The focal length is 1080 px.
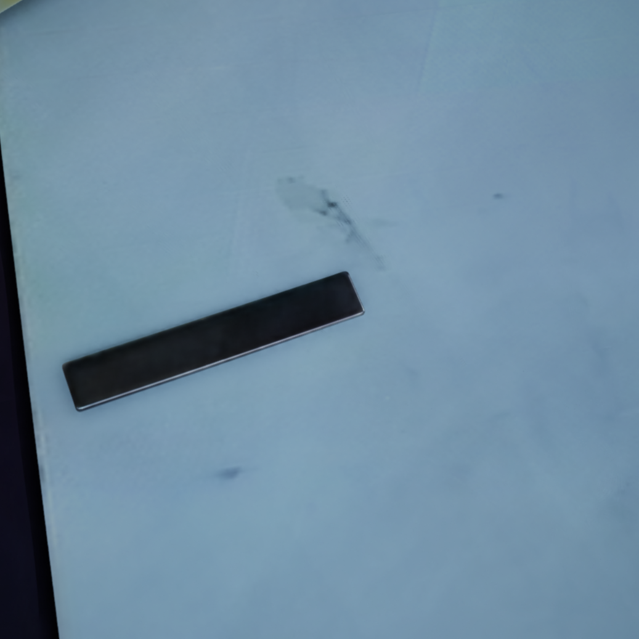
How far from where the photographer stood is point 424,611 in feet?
0.63

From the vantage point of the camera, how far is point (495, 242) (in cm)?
21.9

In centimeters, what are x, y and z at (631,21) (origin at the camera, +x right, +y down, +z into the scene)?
(7.0, -6.6, 24.3)

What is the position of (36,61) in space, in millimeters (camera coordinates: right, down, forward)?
(-58, -53, 222)

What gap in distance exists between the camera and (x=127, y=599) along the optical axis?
0.611 ft

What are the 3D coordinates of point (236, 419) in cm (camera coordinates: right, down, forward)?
(-1.5, 1.9, 20.0)

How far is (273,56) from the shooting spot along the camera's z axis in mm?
229

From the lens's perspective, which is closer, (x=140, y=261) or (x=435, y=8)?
(x=140, y=261)

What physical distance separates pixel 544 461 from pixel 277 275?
0.203 feet

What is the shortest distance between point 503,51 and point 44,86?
9.8 centimetres

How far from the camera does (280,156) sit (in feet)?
0.72

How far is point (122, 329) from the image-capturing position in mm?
203

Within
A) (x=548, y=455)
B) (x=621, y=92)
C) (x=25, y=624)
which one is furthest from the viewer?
(x=621, y=92)

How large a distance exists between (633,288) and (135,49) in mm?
114

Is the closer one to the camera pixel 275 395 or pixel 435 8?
pixel 275 395

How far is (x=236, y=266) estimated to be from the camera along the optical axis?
0.21 m

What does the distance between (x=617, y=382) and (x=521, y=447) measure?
0.02 meters

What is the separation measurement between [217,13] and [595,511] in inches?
5.05

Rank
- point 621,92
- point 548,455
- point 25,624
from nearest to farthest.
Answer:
1. point 25,624
2. point 548,455
3. point 621,92

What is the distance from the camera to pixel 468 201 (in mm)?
222

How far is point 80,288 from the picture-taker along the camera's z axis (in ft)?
0.67

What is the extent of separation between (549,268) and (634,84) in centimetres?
5.0
